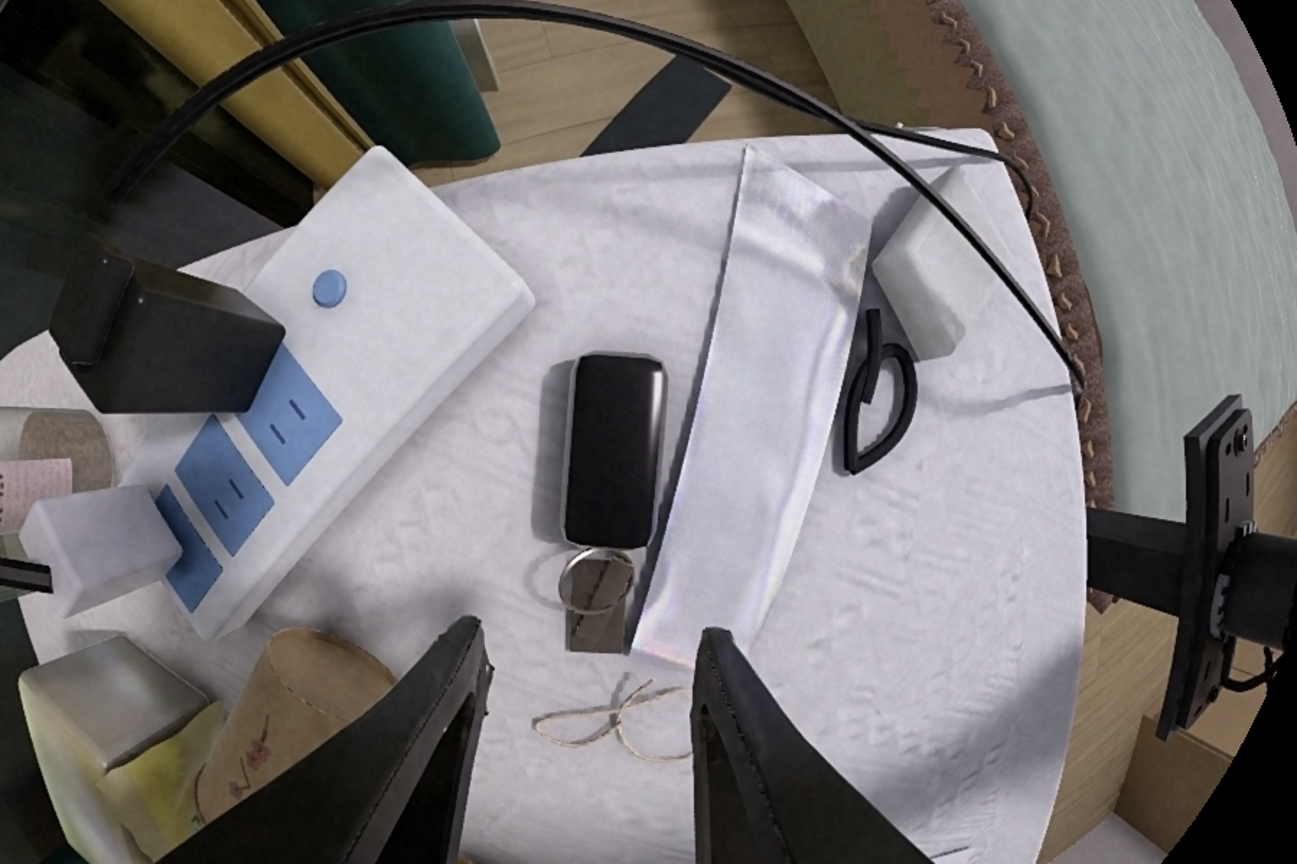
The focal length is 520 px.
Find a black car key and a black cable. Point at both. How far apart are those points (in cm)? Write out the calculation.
Black car key: pixel (612, 381), depth ~ 15.1 cm
Black cable: pixel (697, 52), depth ~ 10.4 cm
Difference across the image ~ 8.0 cm
Depth difference = 15.1 - 10.4 = 4.7 cm
Distance = sqrt(difference across the image**2 + depth difference**2) = sqrt(8.0**2 + 4.7**2) = 9.3 cm
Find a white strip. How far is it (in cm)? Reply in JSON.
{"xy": [746, 521], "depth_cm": 15.9}
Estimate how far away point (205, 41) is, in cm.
32.0
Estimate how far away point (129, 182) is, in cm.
8.0
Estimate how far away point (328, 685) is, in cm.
13.6
